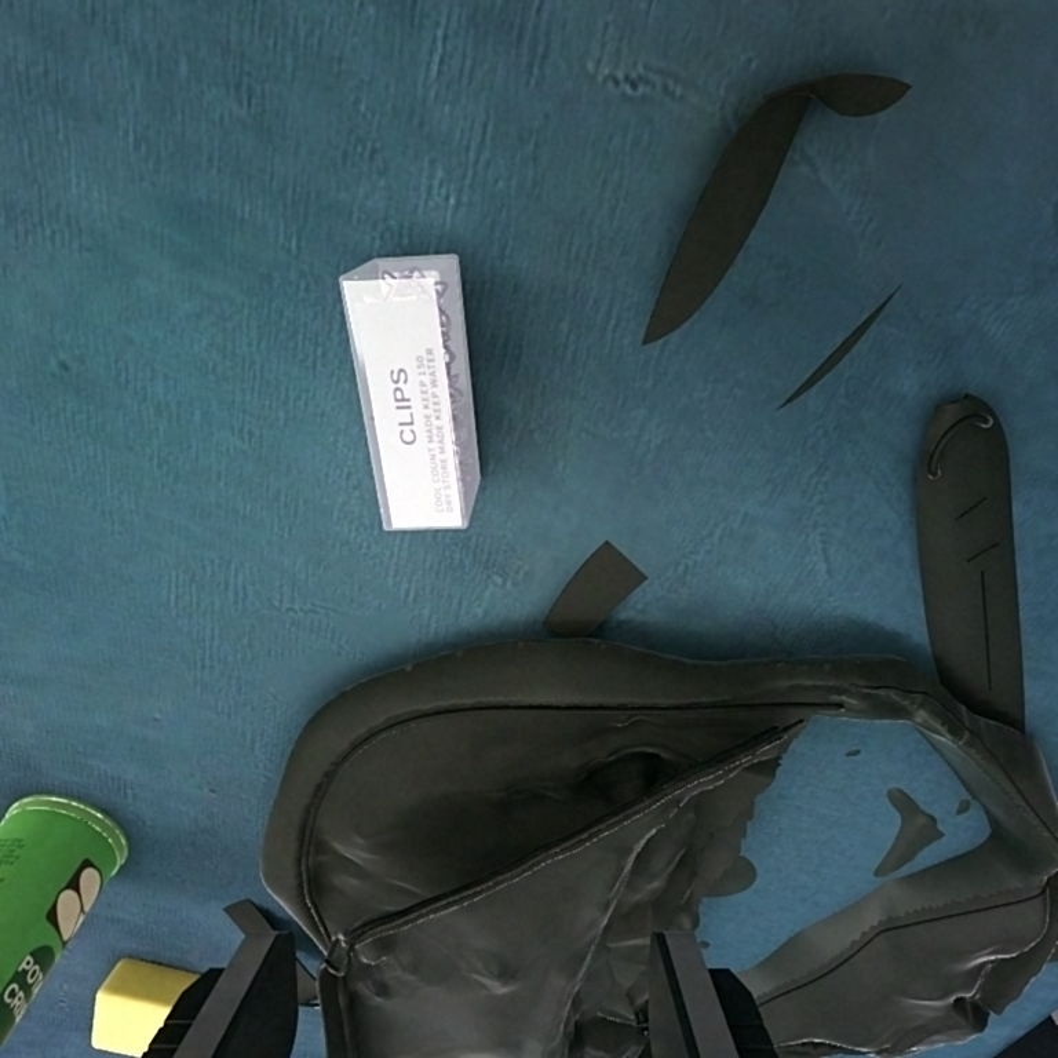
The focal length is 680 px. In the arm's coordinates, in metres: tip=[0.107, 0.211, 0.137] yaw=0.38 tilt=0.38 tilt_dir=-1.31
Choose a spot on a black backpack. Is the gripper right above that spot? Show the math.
Black backpack: at (524, 795)
Where the gripper would land: (527, 493)
Error right in the picture ≈ 0.000 m
Error up in the picture ≈ -0.145 m
Picture right, in the arm's axes = (cos(yaw), sin(yaw)) = (cos(0.38), sin(0.38)) = (0.929, 0.371)
Picture up, in the arm's axes = (-sin(yaw), cos(yaw)) = (-0.371, 0.929)
Move = error right × picture right + error up × picture up = 0.000 × (0.929, 0.371) + (-0.145) × (-0.371, 0.929) = (0.054, -0.135) m
Goal = tip + move = (0.107, 0.211) + (0.054, -0.135) = (0.161, 0.076) m
Distance to move = √(0.054² + (-0.135)²) = 0.145 m
Lined up (within 0.02 m)? 0.145 ≥ 0.02, so no
